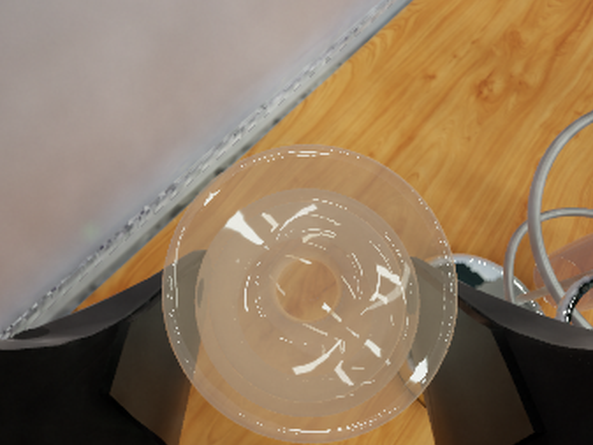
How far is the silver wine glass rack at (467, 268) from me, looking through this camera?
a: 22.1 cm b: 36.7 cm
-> b: 36.7 cm
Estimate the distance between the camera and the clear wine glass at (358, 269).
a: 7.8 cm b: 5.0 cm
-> a: 7.8 cm
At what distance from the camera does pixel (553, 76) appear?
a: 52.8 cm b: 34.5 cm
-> a: 52.8 cm
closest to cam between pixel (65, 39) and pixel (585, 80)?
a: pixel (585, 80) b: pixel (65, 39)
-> b: pixel (65, 39)
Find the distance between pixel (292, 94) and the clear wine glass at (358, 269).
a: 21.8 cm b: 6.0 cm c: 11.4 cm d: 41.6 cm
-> d: 41.6 cm
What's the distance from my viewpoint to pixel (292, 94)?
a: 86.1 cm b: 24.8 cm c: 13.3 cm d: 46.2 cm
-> d: 46.2 cm
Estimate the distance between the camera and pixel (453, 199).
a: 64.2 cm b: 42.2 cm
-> b: 42.2 cm
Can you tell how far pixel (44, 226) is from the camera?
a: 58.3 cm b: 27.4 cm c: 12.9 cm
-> b: 27.4 cm
